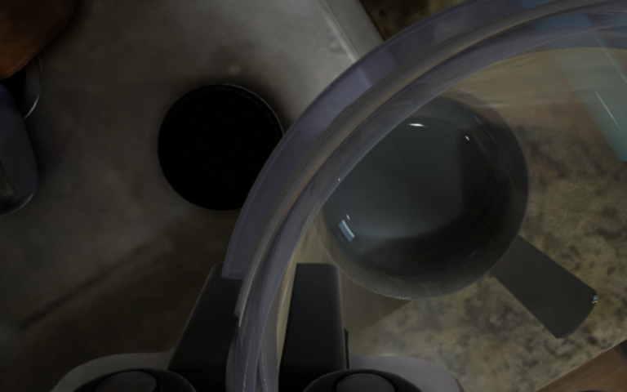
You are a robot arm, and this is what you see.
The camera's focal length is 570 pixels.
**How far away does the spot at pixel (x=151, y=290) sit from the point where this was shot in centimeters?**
~47.0 centimeters

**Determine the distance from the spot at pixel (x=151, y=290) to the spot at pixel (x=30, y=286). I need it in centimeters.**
~10.0 centimeters

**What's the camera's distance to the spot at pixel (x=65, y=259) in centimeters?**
~46.5 centimeters

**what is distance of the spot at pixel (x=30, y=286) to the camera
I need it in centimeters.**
~46.9 centimeters

